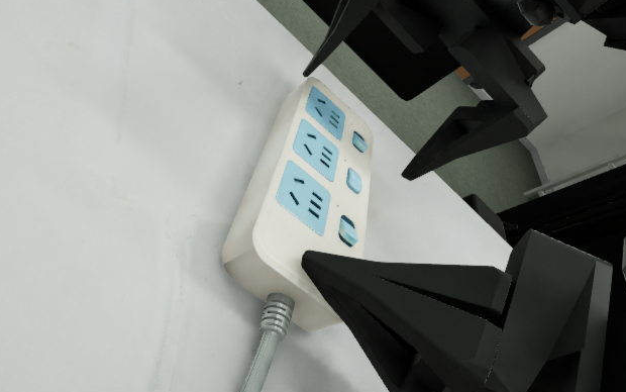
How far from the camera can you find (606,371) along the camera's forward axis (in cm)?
13.9

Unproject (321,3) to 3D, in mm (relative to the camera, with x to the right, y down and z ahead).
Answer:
(15, -394, 779)

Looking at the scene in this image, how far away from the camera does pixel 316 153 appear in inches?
9.50

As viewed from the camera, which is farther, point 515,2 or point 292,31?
point 292,31

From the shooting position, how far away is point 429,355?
14.7 centimetres

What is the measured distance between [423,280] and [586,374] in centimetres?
5.1

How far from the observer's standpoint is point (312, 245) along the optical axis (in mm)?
202

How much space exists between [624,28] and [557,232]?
4.060ft

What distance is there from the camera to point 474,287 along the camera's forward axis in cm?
15.6

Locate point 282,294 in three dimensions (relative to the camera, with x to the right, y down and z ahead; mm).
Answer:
(-16, 45, 190)

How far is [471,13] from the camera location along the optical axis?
0.828ft

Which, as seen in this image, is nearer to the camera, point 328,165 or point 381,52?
point 328,165

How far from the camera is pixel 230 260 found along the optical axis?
186 mm

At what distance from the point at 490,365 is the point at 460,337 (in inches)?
0.40

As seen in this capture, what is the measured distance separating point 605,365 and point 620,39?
458 millimetres

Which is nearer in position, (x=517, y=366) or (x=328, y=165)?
(x=517, y=366)

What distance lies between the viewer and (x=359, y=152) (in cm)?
28.1
